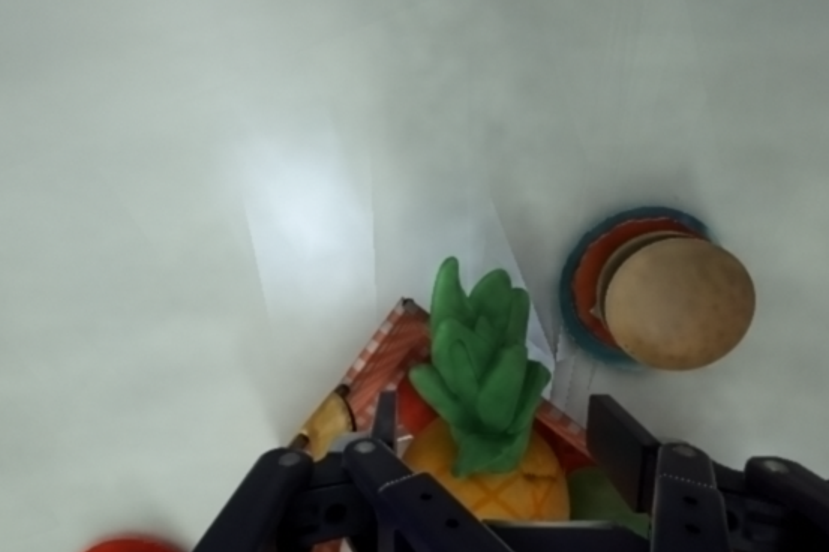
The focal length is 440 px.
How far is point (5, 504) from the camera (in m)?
0.313
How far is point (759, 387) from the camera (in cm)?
29.3
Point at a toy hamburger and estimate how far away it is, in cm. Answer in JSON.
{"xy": [660, 321], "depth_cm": 21.5}
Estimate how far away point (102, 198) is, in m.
0.271
